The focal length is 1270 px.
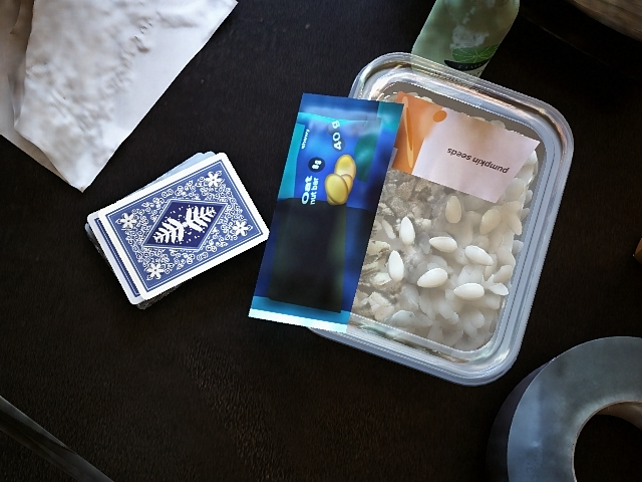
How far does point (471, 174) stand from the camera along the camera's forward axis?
758mm

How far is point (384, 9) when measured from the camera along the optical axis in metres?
0.855

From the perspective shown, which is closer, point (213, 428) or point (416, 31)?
point (213, 428)

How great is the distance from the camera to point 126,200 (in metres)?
0.778

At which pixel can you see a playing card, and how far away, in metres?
(204, 210), 0.783 metres

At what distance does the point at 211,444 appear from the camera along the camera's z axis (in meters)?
0.758

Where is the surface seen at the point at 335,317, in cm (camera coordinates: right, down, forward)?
(0.8, 4.3, 71.5)

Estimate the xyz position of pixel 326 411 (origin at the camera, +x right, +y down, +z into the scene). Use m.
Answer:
(0.003, 0.104, 0.773)

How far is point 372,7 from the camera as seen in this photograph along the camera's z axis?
0.854 metres

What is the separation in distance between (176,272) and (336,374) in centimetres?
11.7

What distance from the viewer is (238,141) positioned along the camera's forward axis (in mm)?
814

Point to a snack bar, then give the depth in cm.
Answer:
(338,165), 73.4 cm

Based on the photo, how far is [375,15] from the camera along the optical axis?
85.3 cm

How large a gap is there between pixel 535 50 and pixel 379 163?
18.6 cm

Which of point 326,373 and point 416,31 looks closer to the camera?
point 326,373

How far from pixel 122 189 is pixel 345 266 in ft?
0.541

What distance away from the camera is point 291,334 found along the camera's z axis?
0.783 metres

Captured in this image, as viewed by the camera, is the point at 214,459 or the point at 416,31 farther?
the point at 416,31

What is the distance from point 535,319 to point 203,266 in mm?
214
